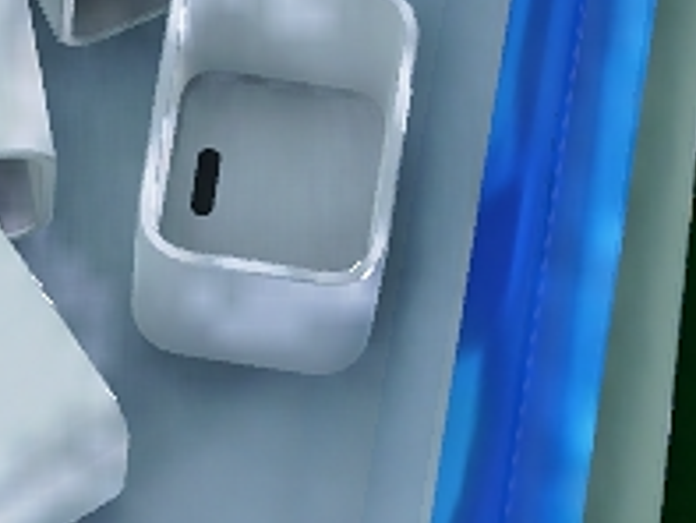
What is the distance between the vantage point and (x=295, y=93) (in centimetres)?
93.3

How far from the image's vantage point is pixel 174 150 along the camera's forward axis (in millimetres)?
929

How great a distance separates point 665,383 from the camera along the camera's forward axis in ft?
3.05

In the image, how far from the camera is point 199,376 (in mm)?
923

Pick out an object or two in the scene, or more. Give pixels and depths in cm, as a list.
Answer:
- casing (12,443): 88.7 cm

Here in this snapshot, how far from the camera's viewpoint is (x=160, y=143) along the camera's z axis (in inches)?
35.33

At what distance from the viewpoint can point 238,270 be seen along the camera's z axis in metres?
0.89

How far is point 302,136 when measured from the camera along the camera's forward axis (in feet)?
3.06

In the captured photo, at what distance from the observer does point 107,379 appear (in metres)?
0.92
